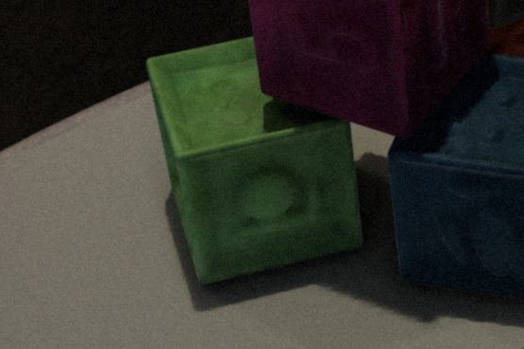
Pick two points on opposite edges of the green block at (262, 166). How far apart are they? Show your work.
Actual size ≈ 7.5 cm
Edge pixels: (236, 40), (283, 265)
Apparent size = √((283 - 236)² + (265 - 40)²) = 230 px
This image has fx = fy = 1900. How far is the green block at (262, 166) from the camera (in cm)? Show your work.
Depth = focal length · actual size / apparent size = 1900 · 7.5 / 230 = 62.0 cm
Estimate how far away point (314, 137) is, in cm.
59.0
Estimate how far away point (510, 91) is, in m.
0.596
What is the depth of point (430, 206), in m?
0.586
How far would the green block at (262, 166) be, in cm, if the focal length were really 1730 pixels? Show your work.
Depth = focal length · actual size / apparent size = 1730 · 7.5 / 230 = 56.4 cm
